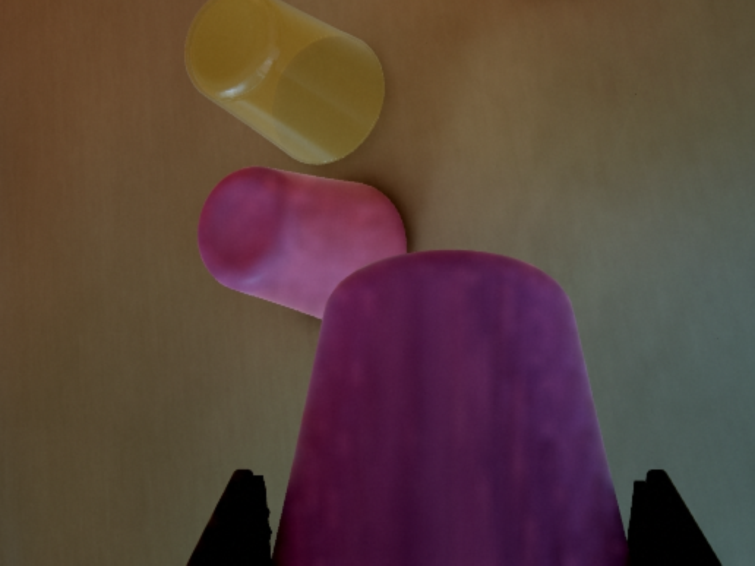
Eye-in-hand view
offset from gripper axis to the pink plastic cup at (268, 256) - Left 2.8 inches, then up 0.2 inches
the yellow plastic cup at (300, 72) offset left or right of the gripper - Left 2.5 inches
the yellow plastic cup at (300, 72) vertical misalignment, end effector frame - Up 2.9 inches
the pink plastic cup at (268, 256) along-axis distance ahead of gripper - 6.0 inches
